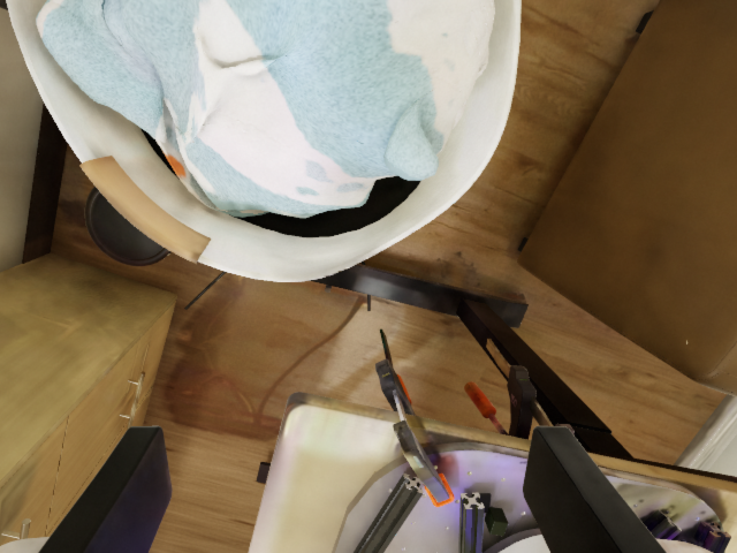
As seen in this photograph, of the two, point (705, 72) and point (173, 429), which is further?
point (173, 429)

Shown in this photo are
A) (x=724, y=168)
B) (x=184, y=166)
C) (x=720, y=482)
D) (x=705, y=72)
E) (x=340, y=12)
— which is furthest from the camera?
(x=705, y=72)

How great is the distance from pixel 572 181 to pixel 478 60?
85.6 cm

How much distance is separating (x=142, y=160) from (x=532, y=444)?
1.467 ft

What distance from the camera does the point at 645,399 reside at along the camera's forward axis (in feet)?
4.79

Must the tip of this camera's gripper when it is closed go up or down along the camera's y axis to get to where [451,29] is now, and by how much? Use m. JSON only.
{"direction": "up", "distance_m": 0.212}

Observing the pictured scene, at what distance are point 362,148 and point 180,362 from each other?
1207 millimetres

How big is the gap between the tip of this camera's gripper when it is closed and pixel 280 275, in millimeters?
294

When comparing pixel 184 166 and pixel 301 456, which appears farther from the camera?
pixel 301 456

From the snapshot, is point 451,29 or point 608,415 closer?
point 451,29

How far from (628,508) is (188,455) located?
1594 mm

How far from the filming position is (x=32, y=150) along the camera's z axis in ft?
3.00

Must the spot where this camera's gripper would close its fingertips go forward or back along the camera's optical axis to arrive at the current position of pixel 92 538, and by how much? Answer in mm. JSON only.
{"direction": "back", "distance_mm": 47}

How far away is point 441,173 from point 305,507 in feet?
1.34

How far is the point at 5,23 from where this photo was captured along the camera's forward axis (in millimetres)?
730

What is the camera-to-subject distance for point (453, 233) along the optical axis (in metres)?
1.21

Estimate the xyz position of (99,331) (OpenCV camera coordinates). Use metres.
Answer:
(-0.630, 0.128, 0.895)

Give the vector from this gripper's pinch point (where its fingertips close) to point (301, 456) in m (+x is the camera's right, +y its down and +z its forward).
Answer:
(-0.071, 0.160, 0.333)

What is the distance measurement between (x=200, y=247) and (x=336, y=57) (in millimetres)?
213

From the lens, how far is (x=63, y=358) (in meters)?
0.78

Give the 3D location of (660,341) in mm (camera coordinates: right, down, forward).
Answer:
(462, 104, 676)

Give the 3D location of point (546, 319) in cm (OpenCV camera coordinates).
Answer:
(56.2, 13.8, 132.7)

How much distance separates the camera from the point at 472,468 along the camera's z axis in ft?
1.47

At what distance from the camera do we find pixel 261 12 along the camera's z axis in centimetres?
28.1

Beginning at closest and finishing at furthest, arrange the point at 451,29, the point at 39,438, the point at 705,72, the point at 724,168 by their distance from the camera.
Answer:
the point at 451,29
the point at 39,438
the point at 724,168
the point at 705,72

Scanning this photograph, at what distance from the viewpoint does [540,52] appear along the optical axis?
1.07m

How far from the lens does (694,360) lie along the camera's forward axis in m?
0.62
